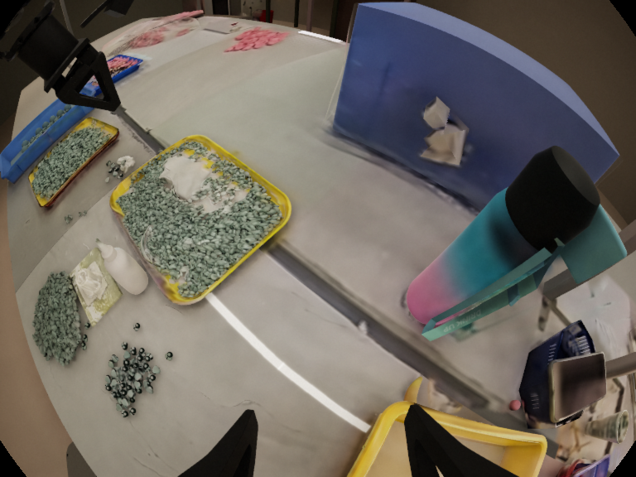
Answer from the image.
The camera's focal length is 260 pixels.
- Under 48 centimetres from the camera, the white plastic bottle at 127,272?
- yes
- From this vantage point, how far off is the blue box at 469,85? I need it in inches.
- approx. 10.4 inches
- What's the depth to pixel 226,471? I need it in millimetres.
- approx. 52 millimetres
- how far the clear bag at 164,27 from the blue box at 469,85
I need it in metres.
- approx. 1.432 metres
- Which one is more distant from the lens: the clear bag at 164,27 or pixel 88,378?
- the clear bag at 164,27
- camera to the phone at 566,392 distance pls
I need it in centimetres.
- approx. 16.9 centimetres
